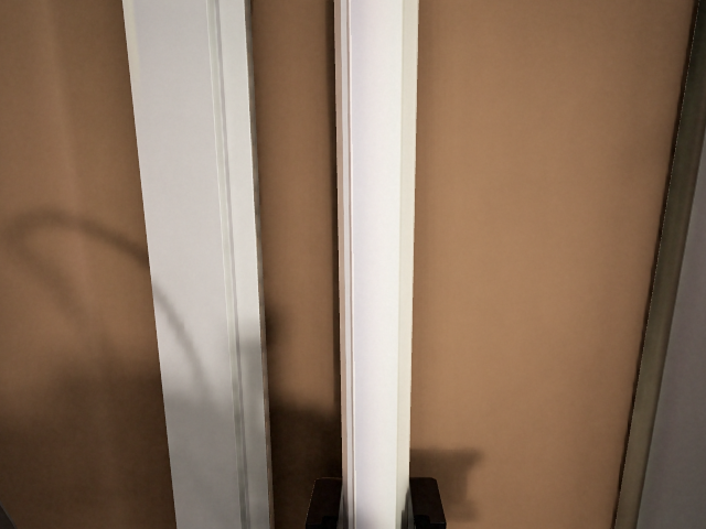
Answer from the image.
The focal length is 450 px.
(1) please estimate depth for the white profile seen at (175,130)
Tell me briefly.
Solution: The depth is 11cm.
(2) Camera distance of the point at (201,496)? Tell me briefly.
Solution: I'd estimate 13cm.
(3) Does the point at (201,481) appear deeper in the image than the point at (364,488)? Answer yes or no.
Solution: Yes.
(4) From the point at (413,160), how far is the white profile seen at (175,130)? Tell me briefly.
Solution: Looks like 6cm.
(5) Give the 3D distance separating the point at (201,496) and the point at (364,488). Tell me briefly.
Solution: Just about 6cm.
